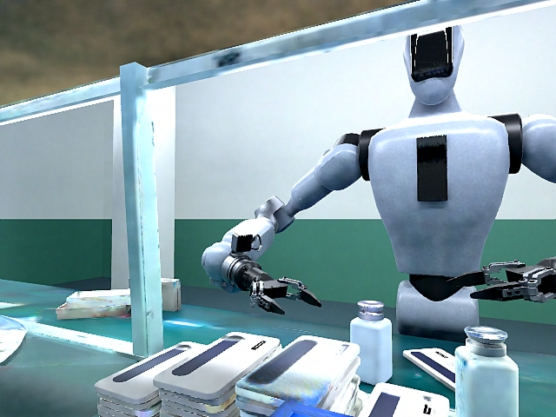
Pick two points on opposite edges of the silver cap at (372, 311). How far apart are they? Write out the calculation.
Real size ≈ 3.8 cm
Edge pixels: (357, 311), (382, 311)
Apparent size = 382 − 357 = 25 px
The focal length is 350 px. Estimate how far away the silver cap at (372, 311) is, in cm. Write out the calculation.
Distance from the camera = focal length × real size / apparent size = 350 × 3.8 / 25 = 53.2 cm
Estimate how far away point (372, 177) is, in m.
0.851
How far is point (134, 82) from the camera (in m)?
0.609
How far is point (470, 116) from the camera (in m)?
0.783
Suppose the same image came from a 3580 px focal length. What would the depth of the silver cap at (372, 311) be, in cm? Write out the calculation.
Distance from the camera = focal length × real size / apparent size = 3580 × 3.8 / 25 = 544.2 cm
